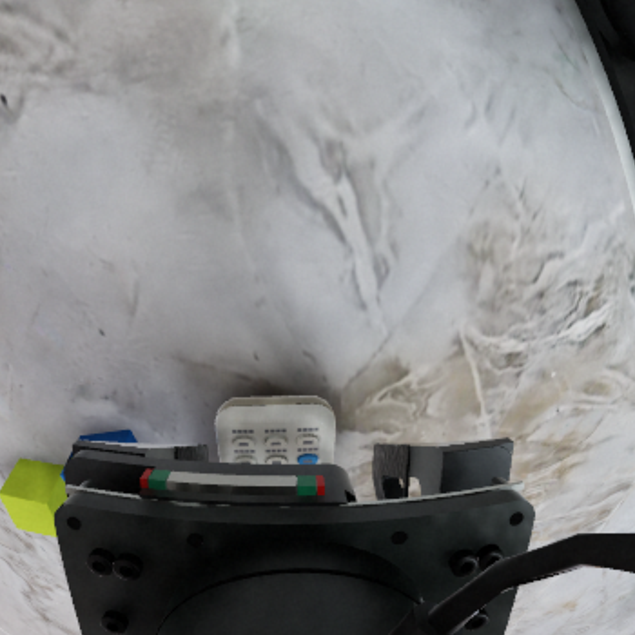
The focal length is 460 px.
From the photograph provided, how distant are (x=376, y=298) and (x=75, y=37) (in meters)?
0.152

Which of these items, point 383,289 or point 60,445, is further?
point 60,445

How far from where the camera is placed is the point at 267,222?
0.164 metres

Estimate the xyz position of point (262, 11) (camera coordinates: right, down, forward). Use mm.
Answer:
(-18, -102, 129)

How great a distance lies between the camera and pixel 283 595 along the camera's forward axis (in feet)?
0.222

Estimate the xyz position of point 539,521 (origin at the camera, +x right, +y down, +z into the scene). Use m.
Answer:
(0.150, 0.145, 0.273)

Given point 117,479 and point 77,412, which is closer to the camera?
point 117,479

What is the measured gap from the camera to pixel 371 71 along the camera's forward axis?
14.2 cm

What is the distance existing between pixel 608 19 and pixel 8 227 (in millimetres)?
255

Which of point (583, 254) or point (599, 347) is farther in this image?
point (599, 347)

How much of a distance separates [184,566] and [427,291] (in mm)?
136

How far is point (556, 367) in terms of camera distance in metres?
0.210

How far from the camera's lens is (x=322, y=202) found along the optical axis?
0.162 meters

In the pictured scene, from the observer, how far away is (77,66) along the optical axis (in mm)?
130

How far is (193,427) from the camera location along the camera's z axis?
0.204 m

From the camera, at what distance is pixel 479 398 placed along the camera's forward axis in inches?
8.34

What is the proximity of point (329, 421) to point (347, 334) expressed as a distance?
0.118 feet

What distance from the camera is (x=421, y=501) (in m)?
0.092

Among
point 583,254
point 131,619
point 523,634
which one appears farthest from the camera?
point 523,634

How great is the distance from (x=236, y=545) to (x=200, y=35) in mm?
150

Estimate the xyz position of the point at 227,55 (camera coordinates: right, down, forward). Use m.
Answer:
(-0.030, -0.088, 0.135)

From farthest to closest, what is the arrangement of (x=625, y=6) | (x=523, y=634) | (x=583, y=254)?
(x=523, y=634), (x=583, y=254), (x=625, y=6)

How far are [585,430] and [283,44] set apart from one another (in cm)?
25.4
